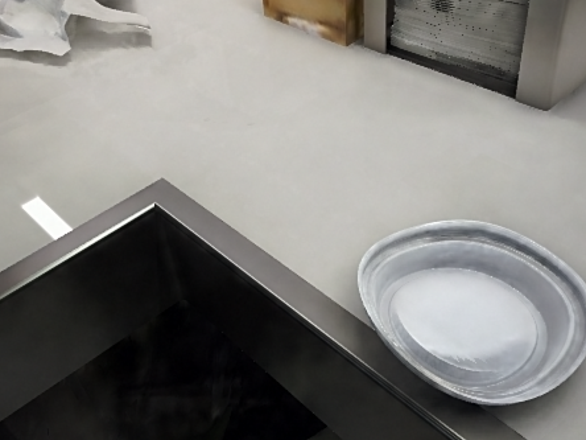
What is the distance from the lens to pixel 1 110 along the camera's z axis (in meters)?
0.458

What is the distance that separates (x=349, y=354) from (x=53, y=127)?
0.272 m

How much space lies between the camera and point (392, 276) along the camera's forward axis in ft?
0.971

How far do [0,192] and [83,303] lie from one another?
0.091m

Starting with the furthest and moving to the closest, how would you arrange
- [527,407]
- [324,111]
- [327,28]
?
[327,28] → [324,111] → [527,407]

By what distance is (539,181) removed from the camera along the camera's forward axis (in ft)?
1.148

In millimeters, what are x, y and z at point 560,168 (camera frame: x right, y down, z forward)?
(140, -26, 357)

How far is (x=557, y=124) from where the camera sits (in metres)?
0.386

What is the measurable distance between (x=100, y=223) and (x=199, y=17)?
25.1 cm

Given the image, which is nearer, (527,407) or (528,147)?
(527,407)

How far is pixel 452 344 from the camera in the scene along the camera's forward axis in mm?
267

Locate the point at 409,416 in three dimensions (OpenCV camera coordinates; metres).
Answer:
(0.047, 0.079, 0.261)

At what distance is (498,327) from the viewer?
0.904 ft

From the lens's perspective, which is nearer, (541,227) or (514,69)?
(541,227)

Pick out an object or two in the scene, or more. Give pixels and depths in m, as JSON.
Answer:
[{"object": "large white crumpled paper", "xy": [46, 4], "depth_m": 0.529}]

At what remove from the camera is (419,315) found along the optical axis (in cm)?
28.0

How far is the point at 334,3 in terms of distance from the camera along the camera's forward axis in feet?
1.520

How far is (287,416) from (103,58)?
35.8cm
